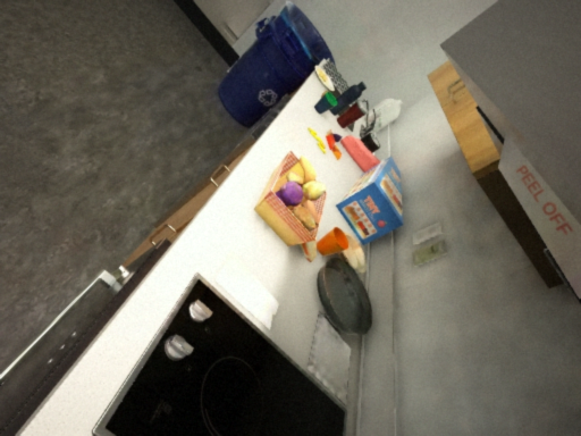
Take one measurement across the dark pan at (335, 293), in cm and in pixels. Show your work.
Actual size ≈ 23.5 cm
Opposite edges: (330, 257), (356, 334)
Size in the image = √((356 - 330)² + (334 - 257)²) = 81 px
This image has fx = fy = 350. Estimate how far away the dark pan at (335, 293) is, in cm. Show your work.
Distance from the camera = focal length × actual size / size in the image = 350 × 23.5 / 81 = 101.5 cm
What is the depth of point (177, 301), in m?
0.63
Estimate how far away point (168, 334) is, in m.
0.58
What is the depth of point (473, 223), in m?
1.12
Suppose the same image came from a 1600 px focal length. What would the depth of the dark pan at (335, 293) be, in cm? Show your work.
Distance from the camera = focal length × actual size / size in the image = 1600 × 23.5 / 81 = 464.2 cm
